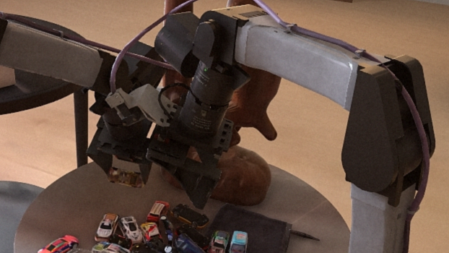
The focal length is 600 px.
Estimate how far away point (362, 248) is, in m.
0.663
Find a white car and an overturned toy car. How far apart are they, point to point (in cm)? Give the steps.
White car: pixel (127, 224), depth ≈ 103.2 cm
Overturned toy car: pixel (195, 220), depth ≈ 107.4 cm
Difference in the image plane ≈ 11.2 cm
Depth difference = 107.4 − 103.2 = 4.2 cm
Distance = √(difference in the image plane² + depth difference²) = √(11.2² + 4.2²) = 12.0 cm
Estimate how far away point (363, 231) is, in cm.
65.6
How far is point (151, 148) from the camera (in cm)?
77.4
